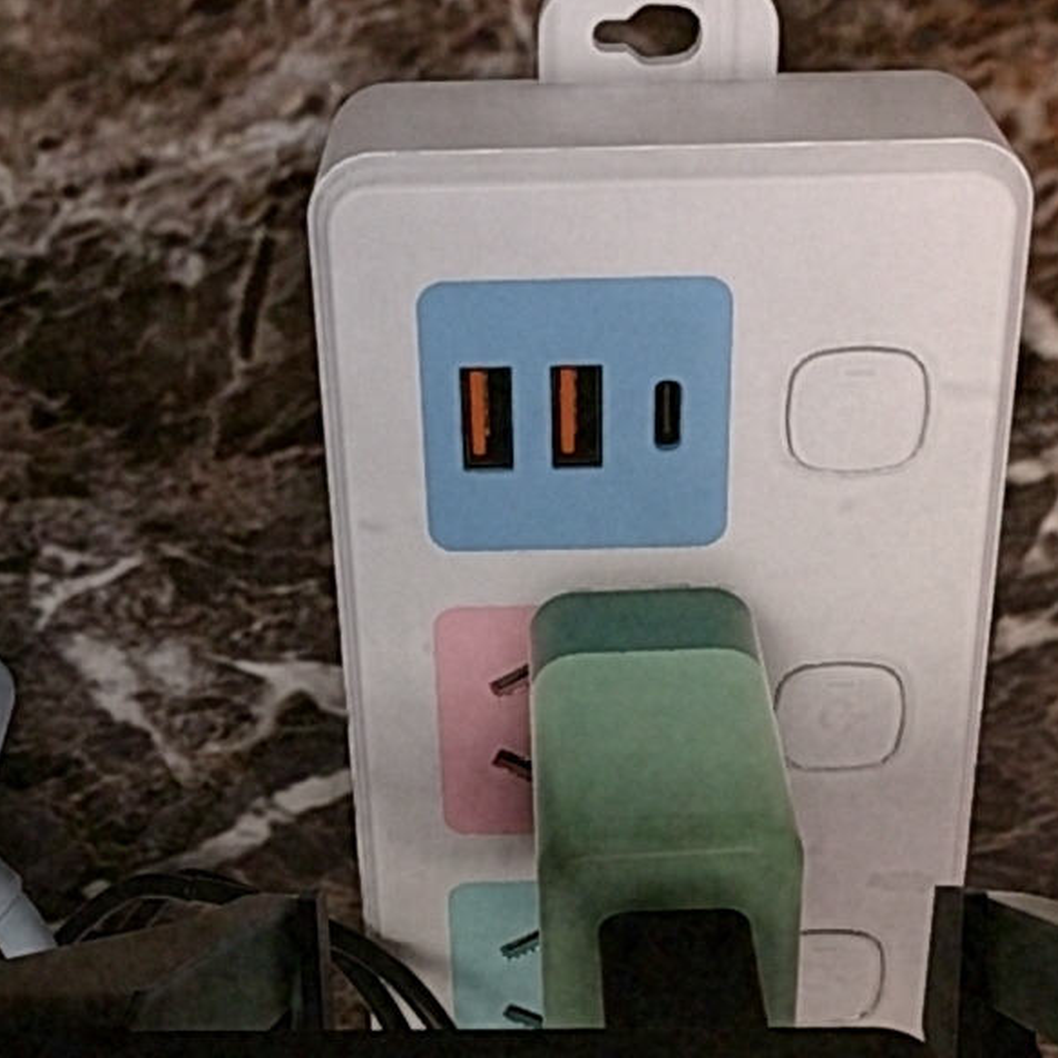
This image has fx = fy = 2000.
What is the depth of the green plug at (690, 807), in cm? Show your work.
Real span ≈ 2.6 cm
Endpoints: (533, 814), (794, 804)
Apparent span = sqrt((794 - 533)^2 + (814 - 804)^2) = 261 px
Distance = focal length * real span / apparent span = 2000 * 2.6 / 261 = 19.9 cm
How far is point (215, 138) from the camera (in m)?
0.241
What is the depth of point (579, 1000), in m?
0.203
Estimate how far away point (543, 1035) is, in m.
0.123
